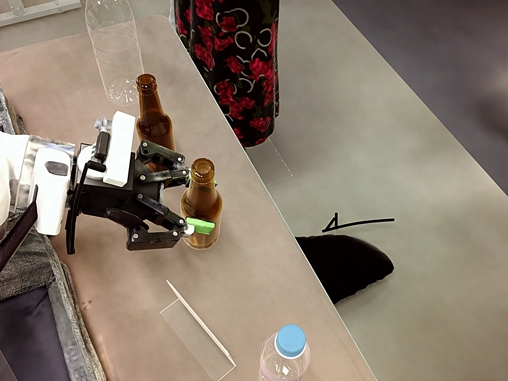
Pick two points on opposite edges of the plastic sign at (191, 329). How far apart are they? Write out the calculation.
True size: about 12.1 cm
Endpoints: (171, 304), (226, 373)
Size in the image = sqrt((226 - 171)^2 + (373 - 304)^2) = 88 px
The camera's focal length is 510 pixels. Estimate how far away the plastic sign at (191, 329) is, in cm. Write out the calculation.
Distance = focal length * true size / size in the image = 510 * 12.1 / 88 = 70.1 cm
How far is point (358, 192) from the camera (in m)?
1.87
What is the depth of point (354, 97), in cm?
214.4
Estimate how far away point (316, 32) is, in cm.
237.3
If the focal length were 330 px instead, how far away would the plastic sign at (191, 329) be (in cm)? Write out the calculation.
Distance = focal length * true size / size in the image = 330 * 12.1 / 88 = 45.4 cm
